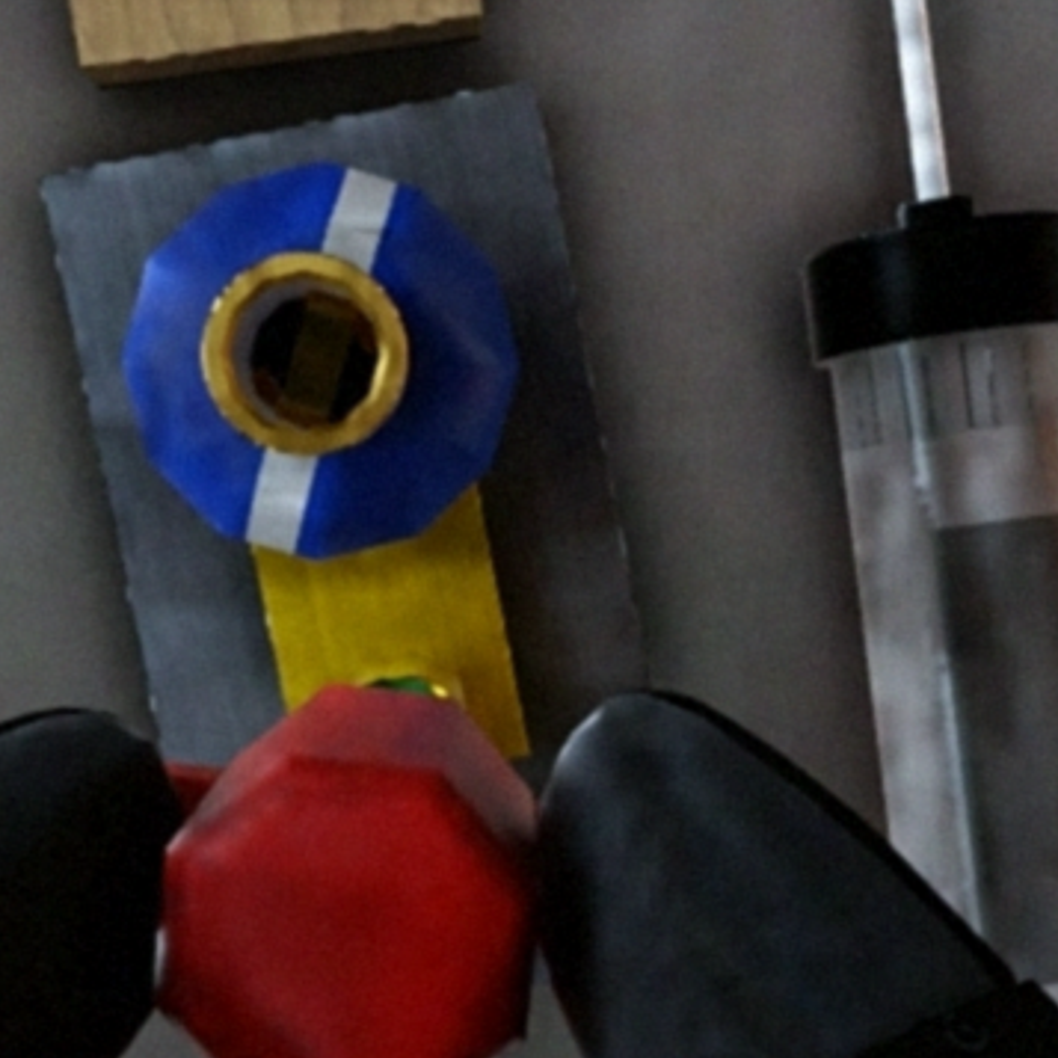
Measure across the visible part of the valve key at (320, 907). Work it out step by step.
Physical size ≈ 2.2 cm
Edges: (163, 899), (538, 918)
Apparent size = √((538 - 163)² + (918 - 899)²) = 375 px
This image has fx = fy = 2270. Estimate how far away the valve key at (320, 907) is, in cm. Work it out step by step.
Distance = focal length × physical size / apparent size = 2270 × 2.2 / 375 = 13.3 cm
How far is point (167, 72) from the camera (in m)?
0.324
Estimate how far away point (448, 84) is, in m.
0.334
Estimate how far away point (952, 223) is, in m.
0.299
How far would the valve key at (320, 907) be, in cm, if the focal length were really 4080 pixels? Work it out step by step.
Distance = focal length × physical size / apparent size = 4080 × 2.2 / 375 = 23.9 cm
